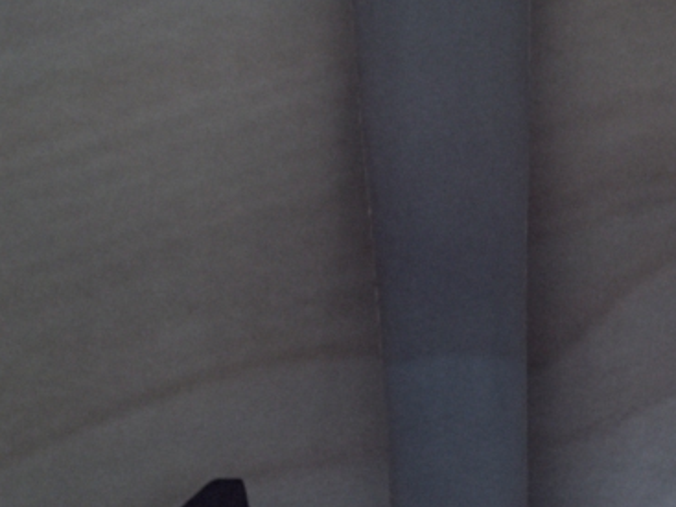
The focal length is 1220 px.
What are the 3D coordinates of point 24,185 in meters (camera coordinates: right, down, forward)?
(-0.040, -0.009, 0.162)

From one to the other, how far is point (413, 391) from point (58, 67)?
0.065 meters

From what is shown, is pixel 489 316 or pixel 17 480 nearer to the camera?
pixel 489 316

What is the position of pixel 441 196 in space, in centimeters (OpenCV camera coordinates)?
(1.1, -0.6, 13.3)

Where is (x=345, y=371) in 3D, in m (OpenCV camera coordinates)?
(0.001, 0.015, 0.158)

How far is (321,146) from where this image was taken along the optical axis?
15.7 cm

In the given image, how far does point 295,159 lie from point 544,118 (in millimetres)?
32

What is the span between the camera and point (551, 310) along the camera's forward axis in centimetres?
15.4

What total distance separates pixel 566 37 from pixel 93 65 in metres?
0.060

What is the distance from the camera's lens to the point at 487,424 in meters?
0.130

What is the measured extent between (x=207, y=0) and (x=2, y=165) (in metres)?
0.034

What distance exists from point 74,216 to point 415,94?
2.03 inches

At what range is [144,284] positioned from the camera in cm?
16.1

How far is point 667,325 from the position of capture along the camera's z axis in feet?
0.500

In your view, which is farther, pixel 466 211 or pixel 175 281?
pixel 175 281

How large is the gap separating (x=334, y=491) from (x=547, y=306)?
3.6cm

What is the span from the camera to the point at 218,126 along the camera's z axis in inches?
6.26

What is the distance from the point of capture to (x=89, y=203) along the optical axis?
6.35 inches

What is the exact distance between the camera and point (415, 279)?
133 millimetres

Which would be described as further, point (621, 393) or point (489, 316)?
point (621, 393)

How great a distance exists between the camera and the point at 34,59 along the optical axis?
0.531ft
